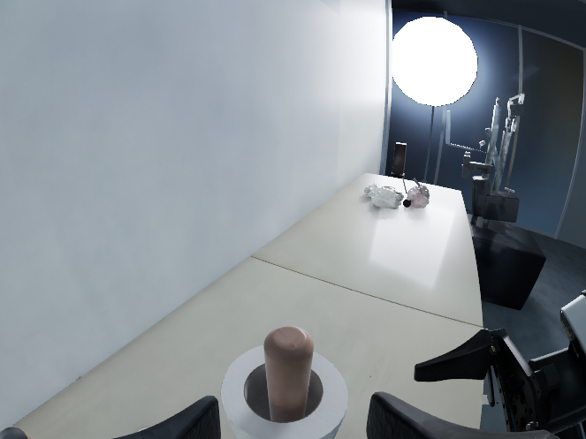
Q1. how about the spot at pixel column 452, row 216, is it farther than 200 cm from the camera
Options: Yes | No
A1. No

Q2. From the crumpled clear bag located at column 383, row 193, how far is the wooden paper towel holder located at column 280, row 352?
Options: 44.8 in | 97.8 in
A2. 44.8 in

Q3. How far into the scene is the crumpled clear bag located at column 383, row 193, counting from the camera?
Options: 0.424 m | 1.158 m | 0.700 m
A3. 1.158 m

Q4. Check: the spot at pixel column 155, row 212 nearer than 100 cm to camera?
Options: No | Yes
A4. Yes

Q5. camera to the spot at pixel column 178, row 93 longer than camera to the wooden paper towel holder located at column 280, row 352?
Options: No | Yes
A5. Yes

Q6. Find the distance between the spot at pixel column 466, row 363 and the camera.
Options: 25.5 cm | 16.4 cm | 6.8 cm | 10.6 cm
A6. 16.4 cm

